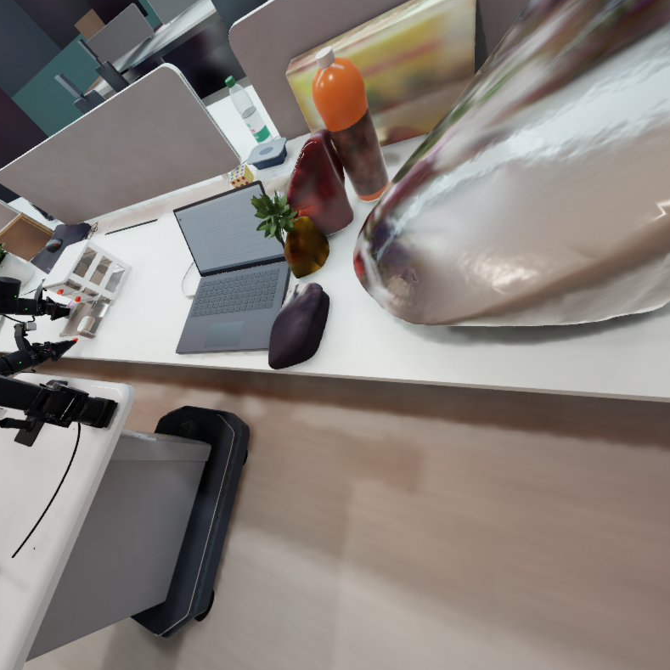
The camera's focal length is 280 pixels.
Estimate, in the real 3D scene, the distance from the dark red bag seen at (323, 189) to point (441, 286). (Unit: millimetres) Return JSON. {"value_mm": 337}
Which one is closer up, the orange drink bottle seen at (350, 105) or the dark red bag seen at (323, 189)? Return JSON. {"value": "orange drink bottle"}
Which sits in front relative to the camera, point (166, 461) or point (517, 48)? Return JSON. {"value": "point (517, 48)"}
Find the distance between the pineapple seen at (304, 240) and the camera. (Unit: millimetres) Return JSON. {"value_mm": 575}
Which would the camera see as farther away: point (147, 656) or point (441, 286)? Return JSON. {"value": "point (147, 656)"}
